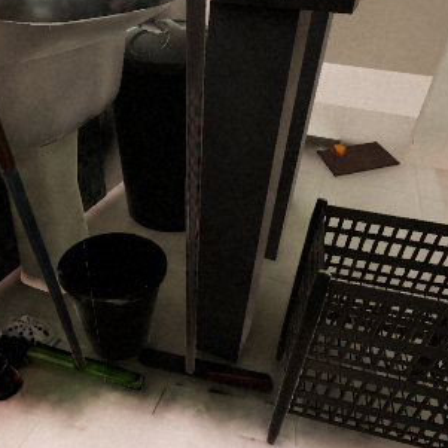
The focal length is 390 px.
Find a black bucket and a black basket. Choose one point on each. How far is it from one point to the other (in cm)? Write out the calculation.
Black bucket: pixel (122, 286), depth ≈ 112.3 cm
Black basket: pixel (319, 280), depth ≈ 59.3 cm
Difference across the image ≈ 40.2 cm
Depth difference = 112.3 − 59.3 = 53.0 cm
Distance = √(difference across the image² + depth difference²) = √(40.2² + 53.0²) = 66.5 cm
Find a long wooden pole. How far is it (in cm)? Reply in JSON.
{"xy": [30, 226], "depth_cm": 65.6}
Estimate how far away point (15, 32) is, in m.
0.61
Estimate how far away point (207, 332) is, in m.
1.02
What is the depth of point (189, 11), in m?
0.44
